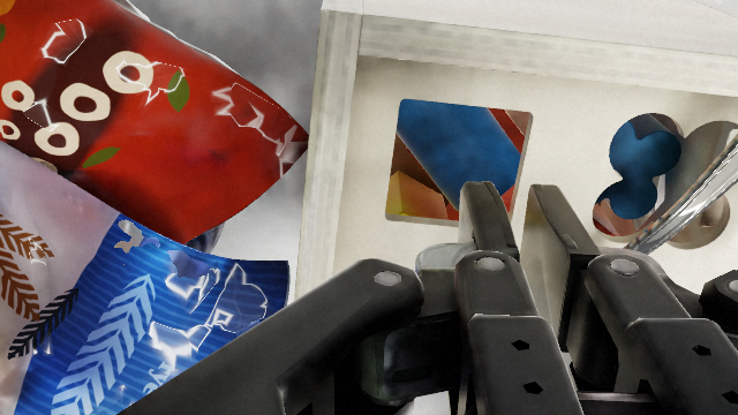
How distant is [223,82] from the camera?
253mm

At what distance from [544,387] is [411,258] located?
0.12 meters

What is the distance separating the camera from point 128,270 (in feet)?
0.89

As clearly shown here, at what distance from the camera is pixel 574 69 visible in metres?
0.17

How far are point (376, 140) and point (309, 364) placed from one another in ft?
0.33

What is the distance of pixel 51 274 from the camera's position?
0.28 meters

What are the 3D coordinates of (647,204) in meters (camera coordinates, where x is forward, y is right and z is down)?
(0.272, 0.103, -0.001)

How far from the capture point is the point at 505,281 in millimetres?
122

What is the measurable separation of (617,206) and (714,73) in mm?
104

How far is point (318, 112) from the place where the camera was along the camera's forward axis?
0.18 meters

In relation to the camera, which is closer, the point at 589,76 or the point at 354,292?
the point at 354,292

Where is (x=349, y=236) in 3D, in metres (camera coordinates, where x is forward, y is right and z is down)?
(0.205, -0.005, 0.008)

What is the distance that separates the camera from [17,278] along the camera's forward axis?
11.03 inches

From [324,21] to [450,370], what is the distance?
0.09 meters

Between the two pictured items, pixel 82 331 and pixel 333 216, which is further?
pixel 82 331

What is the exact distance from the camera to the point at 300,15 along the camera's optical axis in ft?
1.01

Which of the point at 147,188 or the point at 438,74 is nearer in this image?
the point at 438,74
